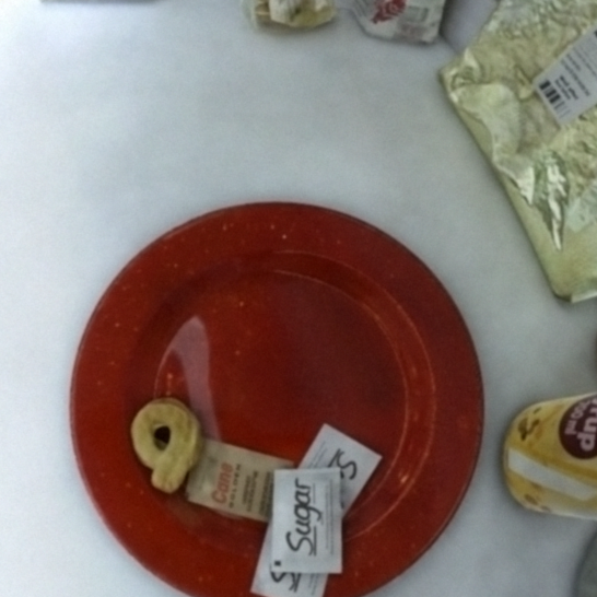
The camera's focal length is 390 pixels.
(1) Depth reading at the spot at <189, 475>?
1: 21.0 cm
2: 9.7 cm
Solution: 1
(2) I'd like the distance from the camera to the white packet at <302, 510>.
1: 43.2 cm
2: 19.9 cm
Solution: 2
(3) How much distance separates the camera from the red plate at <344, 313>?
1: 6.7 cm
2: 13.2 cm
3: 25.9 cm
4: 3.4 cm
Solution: 3
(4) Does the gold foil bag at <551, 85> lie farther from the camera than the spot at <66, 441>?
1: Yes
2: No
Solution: 1
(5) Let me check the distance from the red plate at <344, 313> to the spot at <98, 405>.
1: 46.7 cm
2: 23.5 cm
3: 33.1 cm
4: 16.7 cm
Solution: 4
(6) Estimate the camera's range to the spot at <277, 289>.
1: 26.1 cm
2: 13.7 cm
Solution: 1
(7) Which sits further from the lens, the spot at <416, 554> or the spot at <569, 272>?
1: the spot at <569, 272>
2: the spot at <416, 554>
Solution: 1
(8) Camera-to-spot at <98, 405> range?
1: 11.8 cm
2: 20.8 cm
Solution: 2
